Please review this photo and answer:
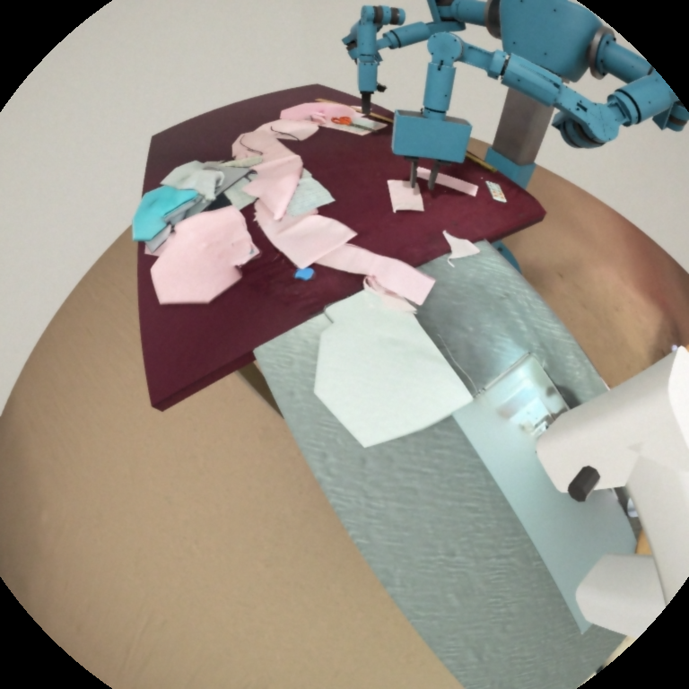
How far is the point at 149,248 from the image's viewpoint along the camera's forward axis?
51.2cm

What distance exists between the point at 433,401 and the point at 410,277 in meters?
0.205

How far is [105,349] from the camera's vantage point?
4.405 ft

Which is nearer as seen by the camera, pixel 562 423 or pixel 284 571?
pixel 562 423

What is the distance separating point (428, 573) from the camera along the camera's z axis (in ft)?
0.845

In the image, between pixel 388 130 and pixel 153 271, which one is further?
pixel 388 130

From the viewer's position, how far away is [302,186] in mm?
585

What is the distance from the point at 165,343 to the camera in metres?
0.407

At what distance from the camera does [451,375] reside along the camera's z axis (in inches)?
14.32

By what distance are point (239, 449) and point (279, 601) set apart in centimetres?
68.8

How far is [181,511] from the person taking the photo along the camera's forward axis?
967mm

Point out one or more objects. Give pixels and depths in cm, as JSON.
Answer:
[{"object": "folded grey fabric", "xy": [195, 209], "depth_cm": 54.4}, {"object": "pale green fabric", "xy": [379, 381], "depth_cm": 36.4}, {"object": "wide pink fabric band", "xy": [327, 235], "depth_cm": 49.6}, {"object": "sewing machine", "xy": [580, 460], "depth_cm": 18.3}, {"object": "pinkish white fabric square", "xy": [414, 198], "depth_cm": 55.2}]

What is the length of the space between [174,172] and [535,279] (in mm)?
1934

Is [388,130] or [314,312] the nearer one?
[314,312]

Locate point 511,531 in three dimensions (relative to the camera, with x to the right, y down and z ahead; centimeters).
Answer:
(21.8, 24.4, 27.2)

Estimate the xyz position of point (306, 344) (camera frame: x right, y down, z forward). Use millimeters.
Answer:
(-54, 1, 402)

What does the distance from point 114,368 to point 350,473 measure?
165.4cm

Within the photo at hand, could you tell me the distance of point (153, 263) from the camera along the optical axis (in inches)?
19.54
